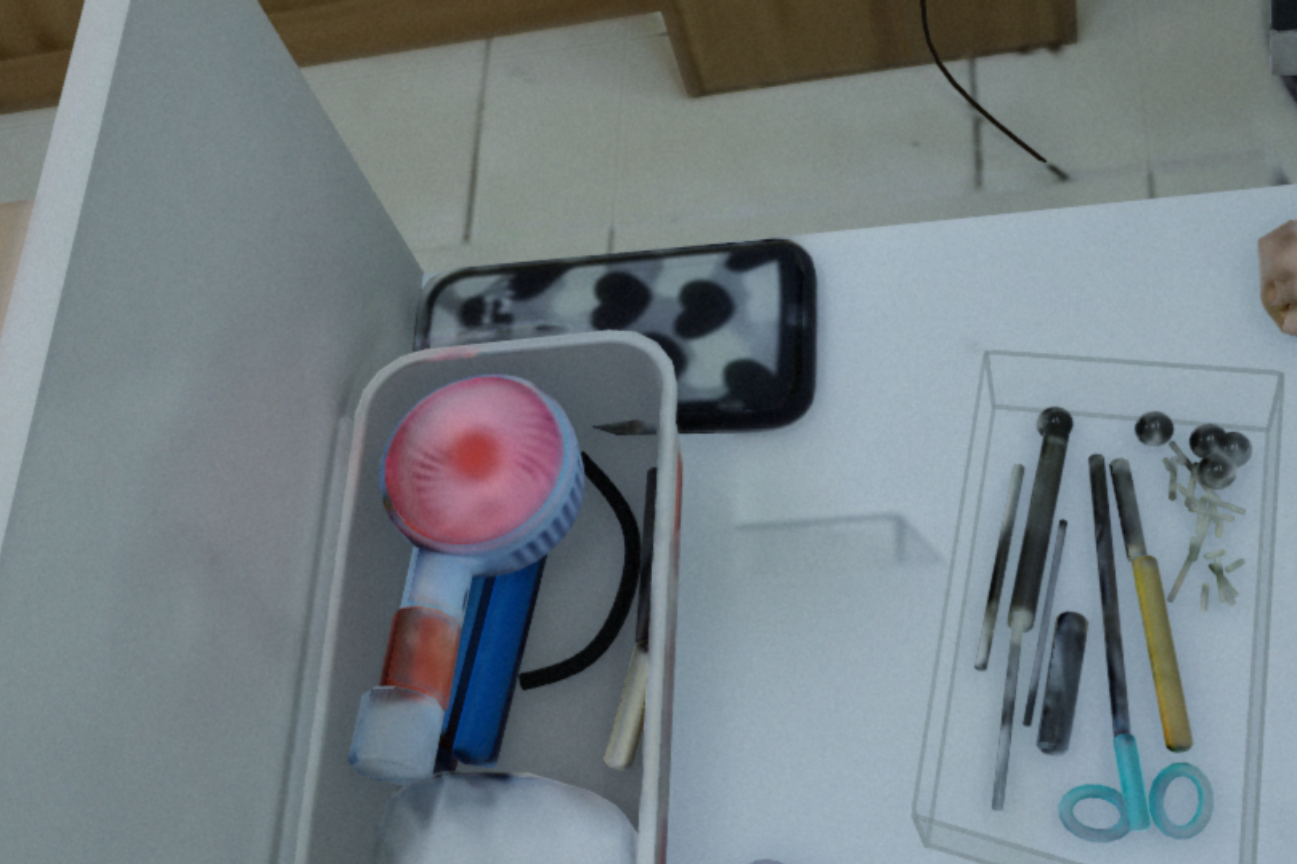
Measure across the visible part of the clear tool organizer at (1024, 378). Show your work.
Real size ≈ 9.8 cm
Edges: (939, 633), (1267, 656)
Size in pixels = sqrt((1267 - 939)^2 + (656 - 633)^2) = 329 px
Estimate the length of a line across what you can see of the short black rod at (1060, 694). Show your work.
Real size ≈ 4.7 cm
Edges: (1051, 756), (1073, 612)
Size in pixels = sqrt((1073 - 1051)^2 + (756 - 612)^2) = 146 px
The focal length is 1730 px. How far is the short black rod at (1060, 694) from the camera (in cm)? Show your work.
Distance = focal length * real size / size in pixels = 1730 * 4.7 / 146 = 55.7 cm
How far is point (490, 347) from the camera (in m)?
0.607
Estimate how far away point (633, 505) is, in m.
0.626
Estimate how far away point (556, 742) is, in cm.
59.3
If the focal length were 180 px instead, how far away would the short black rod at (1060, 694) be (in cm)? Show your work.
Distance = focal length * real size / size in pixels = 180 * 4.7 / 146 = 5.8 cm
